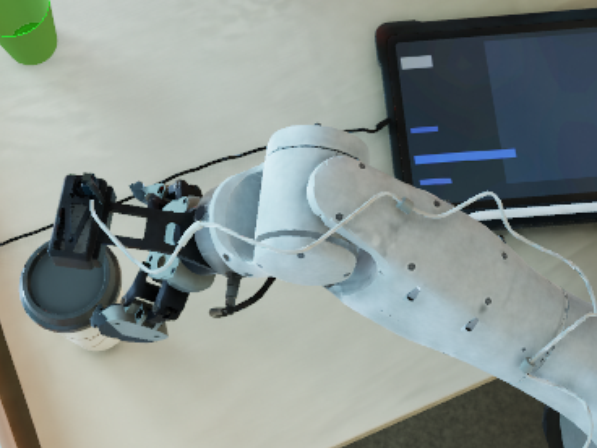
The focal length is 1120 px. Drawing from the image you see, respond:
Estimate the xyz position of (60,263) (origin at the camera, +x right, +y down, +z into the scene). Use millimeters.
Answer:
(-181, 30, 849)

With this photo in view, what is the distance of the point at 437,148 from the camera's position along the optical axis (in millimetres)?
1187

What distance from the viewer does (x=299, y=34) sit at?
125.9 cm

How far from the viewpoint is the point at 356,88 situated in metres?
1.232

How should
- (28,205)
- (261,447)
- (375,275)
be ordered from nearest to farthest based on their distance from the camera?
(375,275) < (261,447) < (28,205)

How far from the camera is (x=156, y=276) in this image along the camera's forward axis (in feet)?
2.968

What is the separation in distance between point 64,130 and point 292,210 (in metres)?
0.531

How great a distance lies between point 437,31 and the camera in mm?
1237

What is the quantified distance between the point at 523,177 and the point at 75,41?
1.714 ft

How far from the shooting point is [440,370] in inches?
44.02

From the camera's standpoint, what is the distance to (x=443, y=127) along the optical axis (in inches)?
47.06

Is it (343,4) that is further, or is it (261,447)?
(343,4)

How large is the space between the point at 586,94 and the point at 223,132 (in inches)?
15.51

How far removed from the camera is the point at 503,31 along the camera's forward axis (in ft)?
4.046

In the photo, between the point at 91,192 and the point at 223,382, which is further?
the point at 223,382

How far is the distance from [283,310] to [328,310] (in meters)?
0.046

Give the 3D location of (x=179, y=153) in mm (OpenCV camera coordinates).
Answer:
(-129, -77, 1213)
